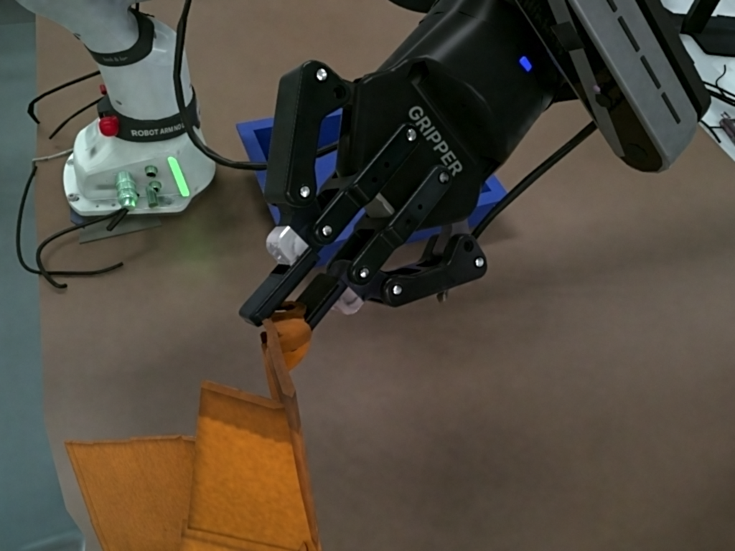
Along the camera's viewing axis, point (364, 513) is 26 inches out.
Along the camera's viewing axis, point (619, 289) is 35 inches out.
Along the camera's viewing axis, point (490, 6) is 10 inches out.
